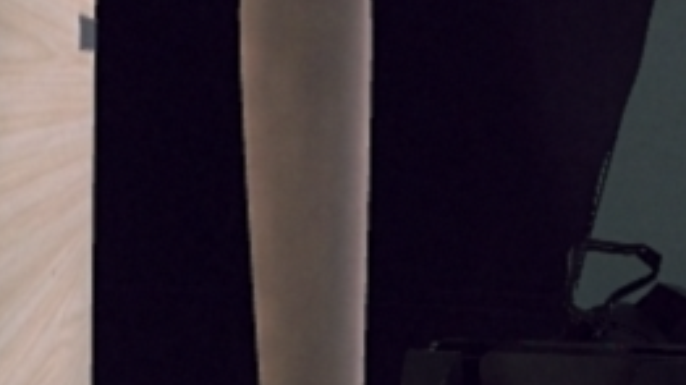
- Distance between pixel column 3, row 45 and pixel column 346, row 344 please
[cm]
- 25.1 cm
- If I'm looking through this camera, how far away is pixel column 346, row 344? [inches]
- 3.5 in
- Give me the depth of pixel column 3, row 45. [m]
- 0.267 m
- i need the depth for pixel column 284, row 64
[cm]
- 9.8 cm
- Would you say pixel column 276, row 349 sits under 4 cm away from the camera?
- no
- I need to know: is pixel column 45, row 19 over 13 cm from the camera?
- yes
